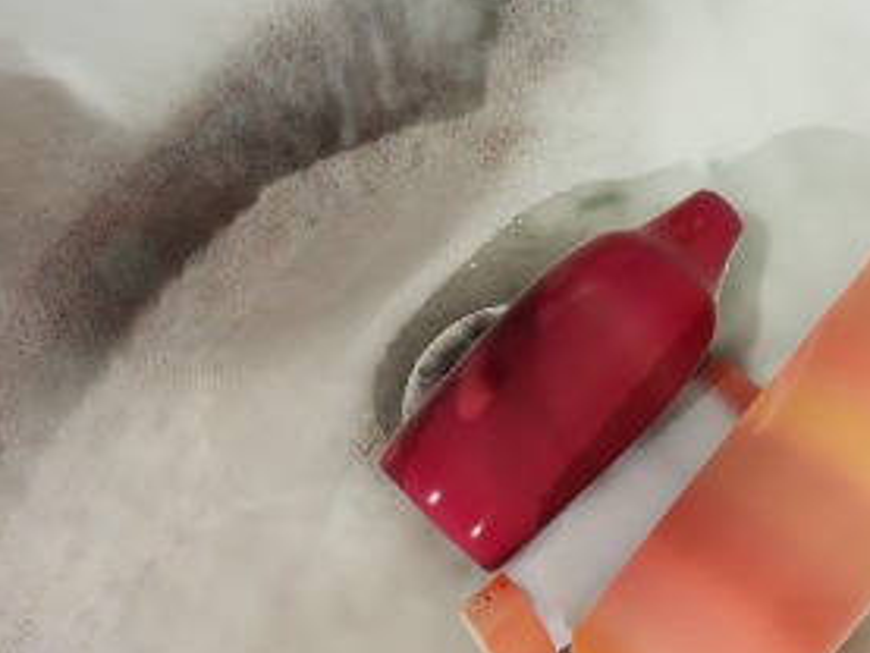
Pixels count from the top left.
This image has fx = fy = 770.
(1) The red bottle at (551, 340), length end to end in centimeters? Number only.
Solution: 17.7
(2) Determine whether the red bottle at (551, 340) is wider than 3 cm. Answer yes or no.
Solution: yes
(3) Can you tell how far the red bottle at (551, 340) is from the camera in centimeters? Number only.
Solution: 30.0
